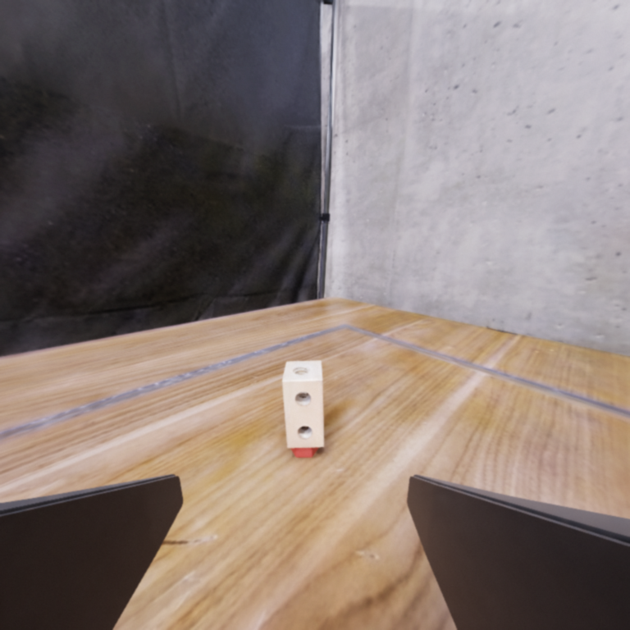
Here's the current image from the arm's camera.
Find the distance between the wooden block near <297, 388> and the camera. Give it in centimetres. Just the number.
17.3
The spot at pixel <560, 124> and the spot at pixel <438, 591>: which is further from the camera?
spot at pixel <560, 124>
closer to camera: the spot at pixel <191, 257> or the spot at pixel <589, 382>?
spot at pixel <589, 382>
